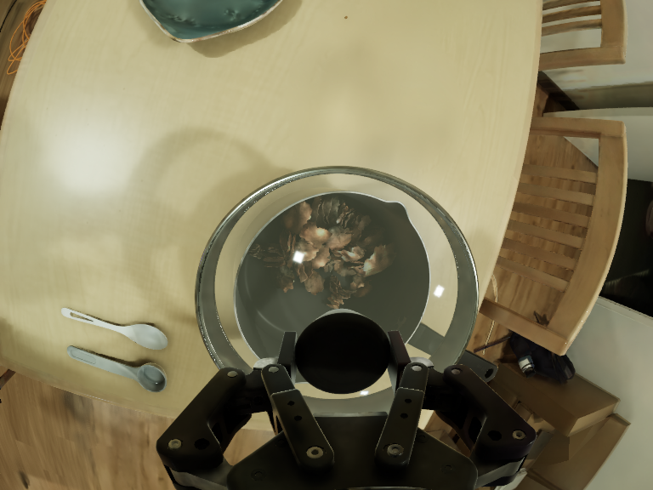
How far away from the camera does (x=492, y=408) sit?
0.11 m

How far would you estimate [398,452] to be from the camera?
8.7 centimetres

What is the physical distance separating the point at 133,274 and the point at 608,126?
829mm

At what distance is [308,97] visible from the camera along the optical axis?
13.69 inches

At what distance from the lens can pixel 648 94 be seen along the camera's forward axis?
868mm

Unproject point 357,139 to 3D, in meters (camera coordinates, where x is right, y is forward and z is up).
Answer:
(0.037, 0.375, 0.127)

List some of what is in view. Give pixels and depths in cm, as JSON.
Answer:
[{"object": "chair", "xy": [597, 256], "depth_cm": 46.6}, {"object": "spoon", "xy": [148, 338], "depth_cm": 35.0}]

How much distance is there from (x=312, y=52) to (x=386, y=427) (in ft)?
1.23

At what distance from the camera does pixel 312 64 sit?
1.114ft

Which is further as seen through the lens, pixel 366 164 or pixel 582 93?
pixel 582 93

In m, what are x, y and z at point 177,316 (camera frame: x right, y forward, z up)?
(-0.180, 0.358, -0.086)

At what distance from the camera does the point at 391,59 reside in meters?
0.36

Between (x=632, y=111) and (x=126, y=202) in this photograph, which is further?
(x=632, y=111)

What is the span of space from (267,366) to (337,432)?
0.168 feet

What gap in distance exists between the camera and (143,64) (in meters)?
0.28

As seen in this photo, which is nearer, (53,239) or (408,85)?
(53,239)

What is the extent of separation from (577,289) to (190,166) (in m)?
0.67

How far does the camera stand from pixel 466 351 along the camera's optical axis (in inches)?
14.94
